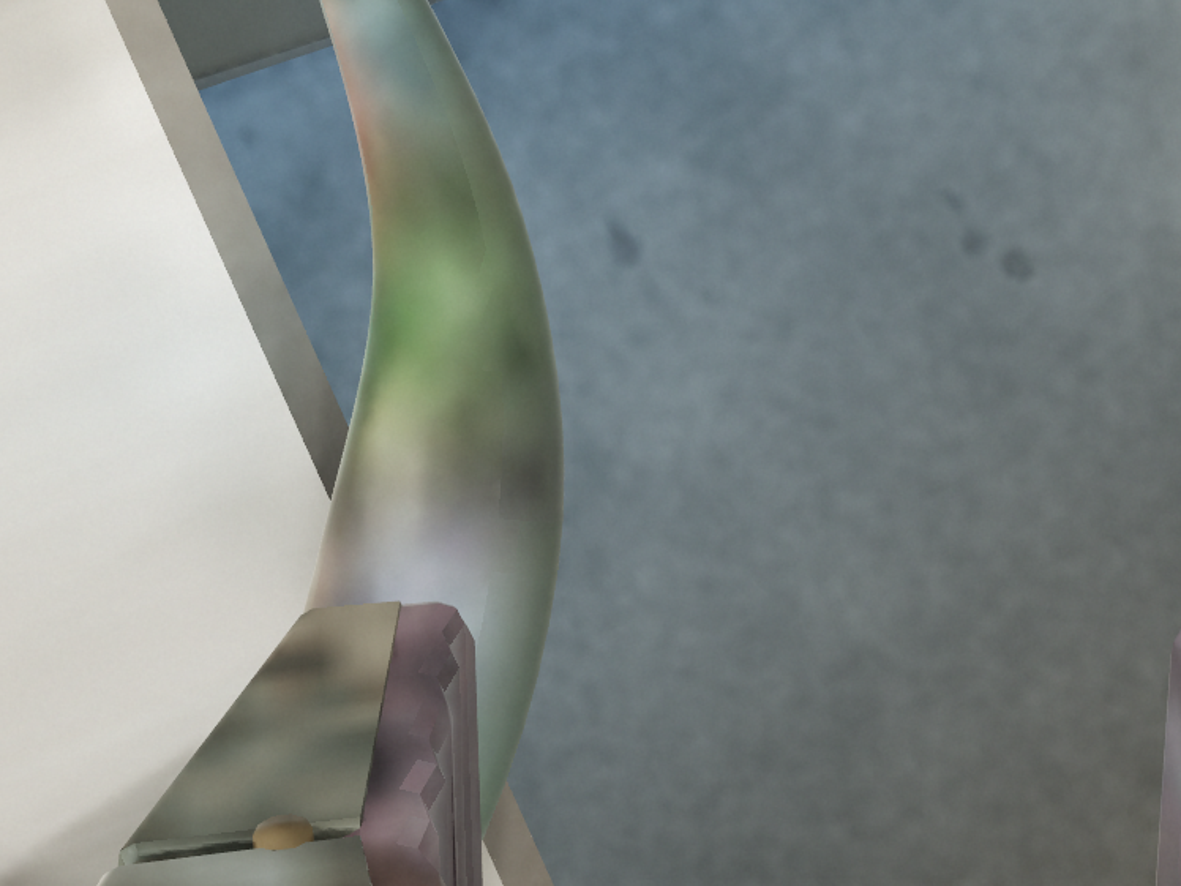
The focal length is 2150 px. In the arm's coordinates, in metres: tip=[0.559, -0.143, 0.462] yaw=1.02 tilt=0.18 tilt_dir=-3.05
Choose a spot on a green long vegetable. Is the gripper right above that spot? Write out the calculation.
Green long vegetable: at (487, 365)
Going straight down, the gripper lands at: (907, 66)
Offset right in the picture ≈ -0.032 m
Offset up in the picture ≈ 0.020 m (measured in the arm's xy plane; from this camera angle, the point appears below the landing spot)
Picture right, in the arm's axes = (cos(yaw), sin(yaw)) = (cos(1.02), sin(1.02)) = (0.523, 0.852)
Picture up, in the arm's axes = (-sin(yaw), cos(yaw)) = (-0.852, 0.523)
Move = offset right × picture right + offset up × picture up = -0.032 × (0.523, 0.852) + 0.020 × (-0.852, 0.523) = (-0.034, -0.017) m
Goal = tip + move = (0.559, -0.143) + (-0.034, -0.017) = (0.525, -0.160) m
Distance to move = √((-0.034)² + (-0.017)²) = 0.038 m
Lined up (within 0.02 m)? 0.038 ≥ 0.02, so no
